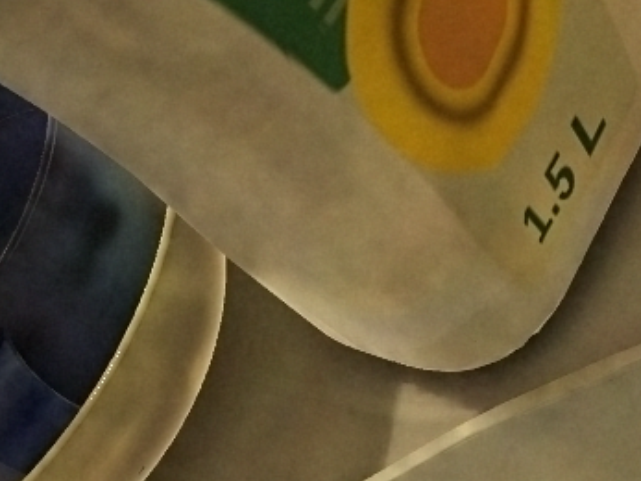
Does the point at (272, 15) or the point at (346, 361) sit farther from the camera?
the point at (346, 361)
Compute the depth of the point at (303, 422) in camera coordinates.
248 mm
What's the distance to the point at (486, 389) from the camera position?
225 mm
